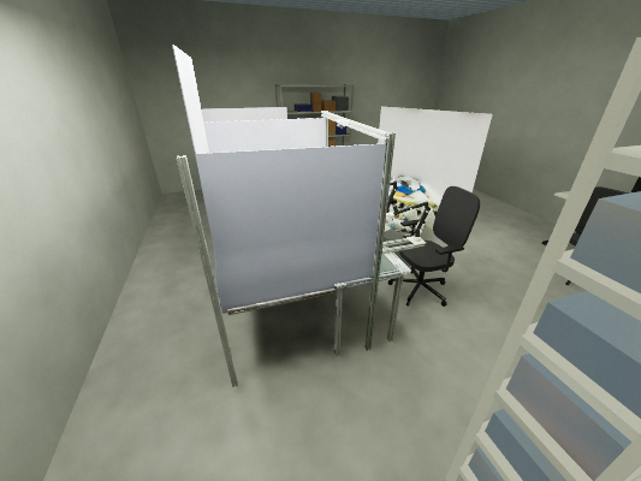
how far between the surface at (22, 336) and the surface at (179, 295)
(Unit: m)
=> 1.41 m
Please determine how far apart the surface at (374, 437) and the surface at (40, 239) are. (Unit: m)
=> 2.59 m
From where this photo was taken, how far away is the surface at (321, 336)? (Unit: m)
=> 2.61 m
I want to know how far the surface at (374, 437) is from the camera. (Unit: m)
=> 1.87 m
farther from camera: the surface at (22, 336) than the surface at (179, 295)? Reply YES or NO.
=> NO
